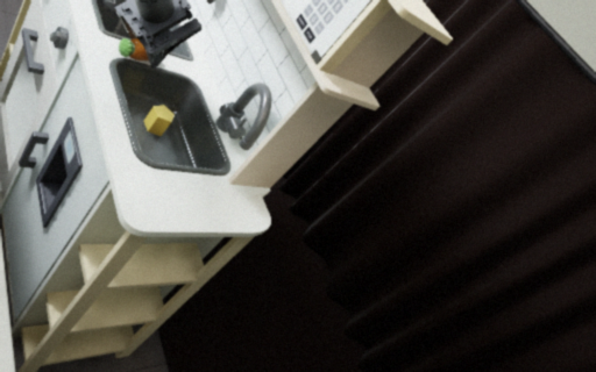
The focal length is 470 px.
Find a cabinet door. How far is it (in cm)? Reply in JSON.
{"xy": [73, 152], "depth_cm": 76.5}
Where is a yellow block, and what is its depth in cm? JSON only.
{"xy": [155, 116], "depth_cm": 82.1}
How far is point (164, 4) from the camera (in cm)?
72.0
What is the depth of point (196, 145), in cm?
86.9
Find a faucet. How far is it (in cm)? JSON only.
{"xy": [264, 105], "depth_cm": 75.8}
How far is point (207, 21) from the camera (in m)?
1.007
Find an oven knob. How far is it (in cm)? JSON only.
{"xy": [59, 41], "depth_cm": 83.9}
